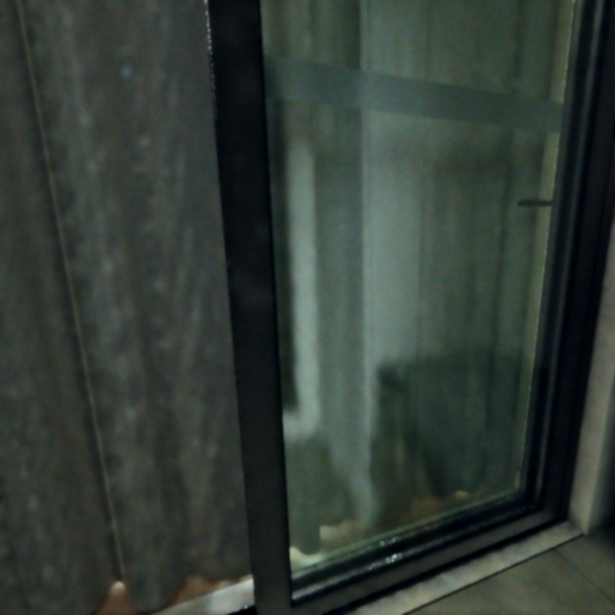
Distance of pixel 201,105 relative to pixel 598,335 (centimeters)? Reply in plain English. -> It comes to 121.4 cm.
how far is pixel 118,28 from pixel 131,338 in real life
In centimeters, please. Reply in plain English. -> About 64.1 cm apart.
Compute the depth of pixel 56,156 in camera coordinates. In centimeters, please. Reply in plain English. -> It's 55.1 cm away.
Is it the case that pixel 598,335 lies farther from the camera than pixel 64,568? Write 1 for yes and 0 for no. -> 1
